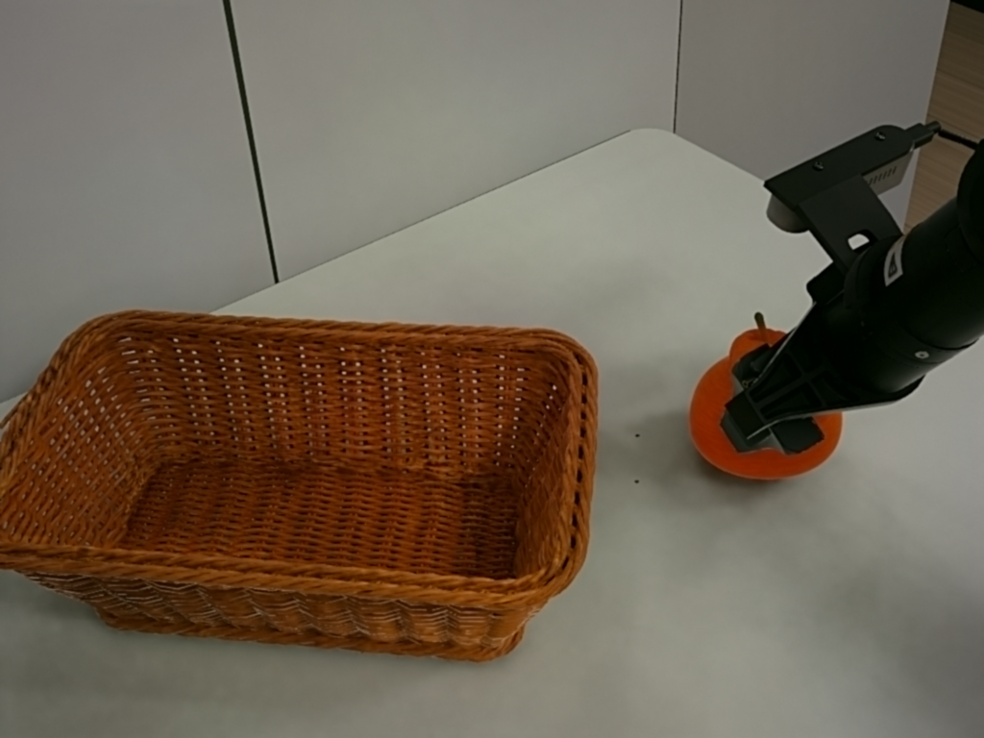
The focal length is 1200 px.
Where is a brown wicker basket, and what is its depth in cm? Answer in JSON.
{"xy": [449, 617], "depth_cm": 56.1}
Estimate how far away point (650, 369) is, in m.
0.789
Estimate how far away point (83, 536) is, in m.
0.642
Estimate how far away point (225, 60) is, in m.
0.767
